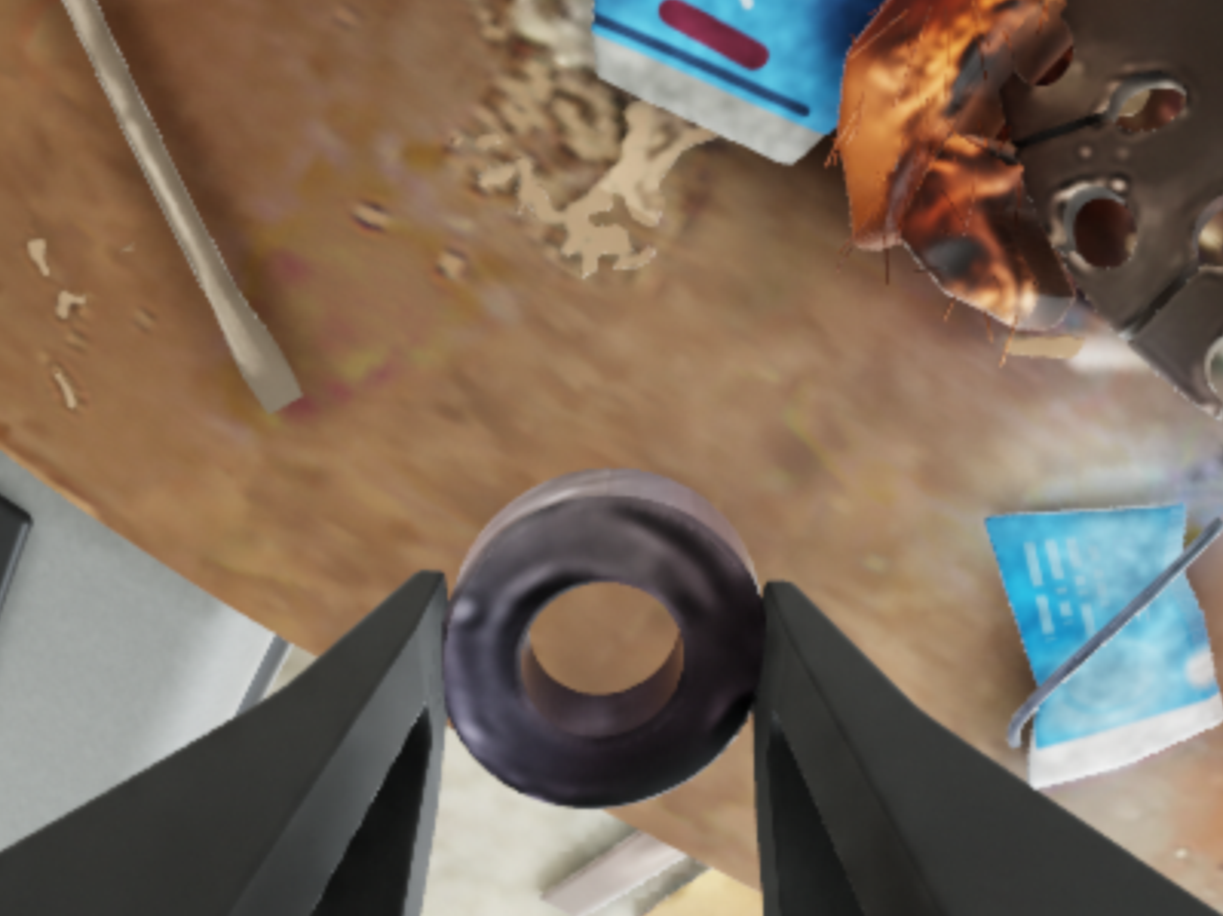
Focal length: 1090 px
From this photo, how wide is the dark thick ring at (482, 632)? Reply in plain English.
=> 3.3 centimeters
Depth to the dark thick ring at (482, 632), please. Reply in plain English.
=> 11.1 centimeters from the camera.
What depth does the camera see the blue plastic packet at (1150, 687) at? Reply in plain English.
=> Approximately 19.0 centimeters.
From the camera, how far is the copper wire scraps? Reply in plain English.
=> About 15.4 centimeters.
